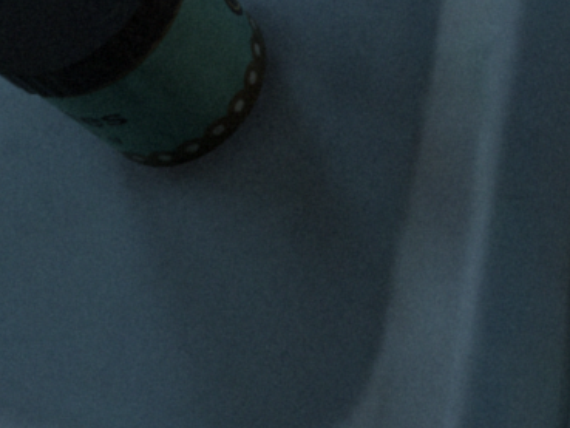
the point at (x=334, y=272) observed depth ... 20.2 centimetres.
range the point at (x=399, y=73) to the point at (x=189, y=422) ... 8.7 centimetres.
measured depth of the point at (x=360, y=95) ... 21.4 centimetres.
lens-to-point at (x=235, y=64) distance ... 20.9 centimetres.
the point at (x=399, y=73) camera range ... 21.2 centimetres.
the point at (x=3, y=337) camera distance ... 22.9 centimetres.
